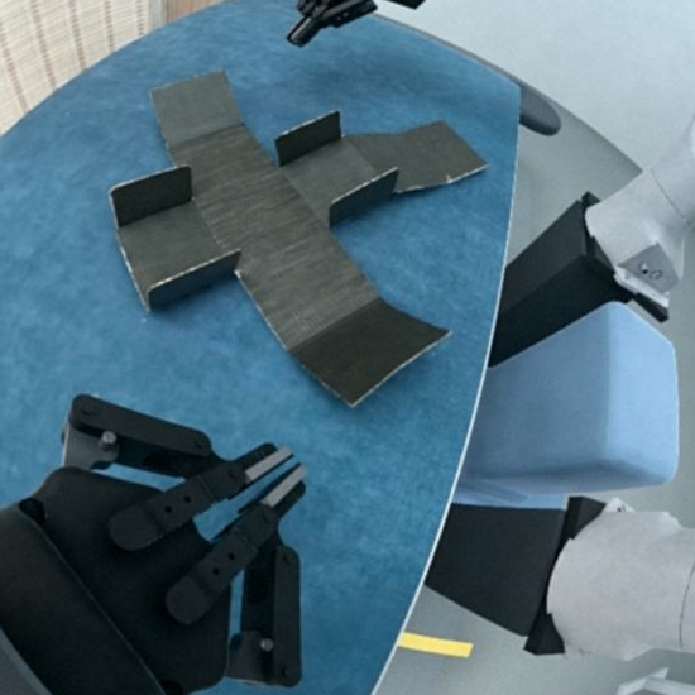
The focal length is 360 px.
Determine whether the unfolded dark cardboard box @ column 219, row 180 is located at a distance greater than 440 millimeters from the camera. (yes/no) no
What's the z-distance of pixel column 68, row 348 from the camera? 244 millimeters
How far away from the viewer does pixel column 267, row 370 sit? 281 millimeters
